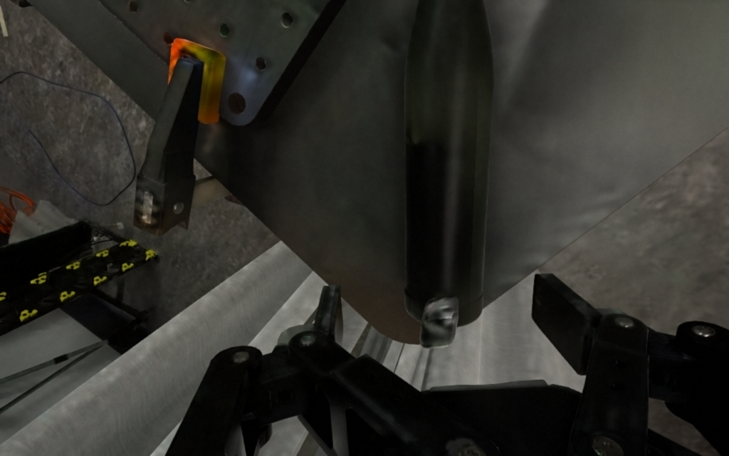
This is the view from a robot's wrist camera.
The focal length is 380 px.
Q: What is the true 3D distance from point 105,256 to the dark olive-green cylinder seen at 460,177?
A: 1.663 m
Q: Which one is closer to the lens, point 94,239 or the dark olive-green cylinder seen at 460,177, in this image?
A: The dark olive-green cylinder seen at 460,177
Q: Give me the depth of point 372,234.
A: 0.225 m
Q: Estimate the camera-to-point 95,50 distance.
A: 0.239 m
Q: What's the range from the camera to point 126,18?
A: 0.208 m
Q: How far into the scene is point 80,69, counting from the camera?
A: 1.413 m
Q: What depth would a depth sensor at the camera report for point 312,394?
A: 0.111 m
